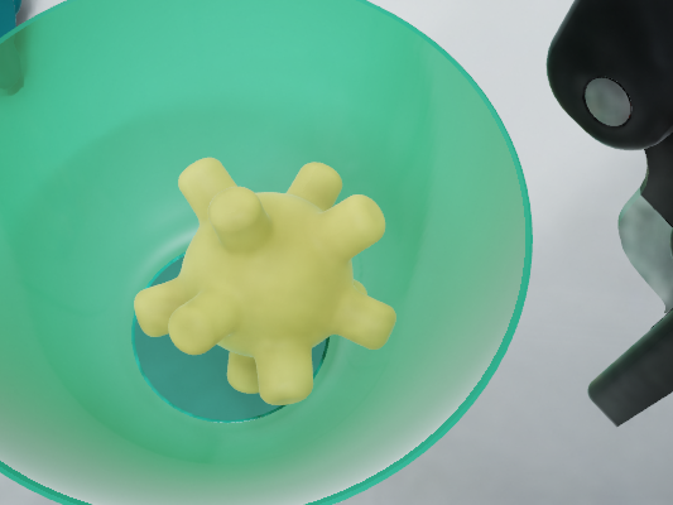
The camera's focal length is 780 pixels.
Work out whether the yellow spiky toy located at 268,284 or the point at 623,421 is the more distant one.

yellow spiky toy located at 268,284

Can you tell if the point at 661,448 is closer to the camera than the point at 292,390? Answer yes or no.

no

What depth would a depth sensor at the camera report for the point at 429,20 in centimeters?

32.7

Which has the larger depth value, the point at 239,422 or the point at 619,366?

point at 239,422

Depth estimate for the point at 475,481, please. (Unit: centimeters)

24.1

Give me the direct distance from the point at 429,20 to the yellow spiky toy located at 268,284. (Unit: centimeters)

17.2

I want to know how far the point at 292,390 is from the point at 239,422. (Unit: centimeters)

4.3

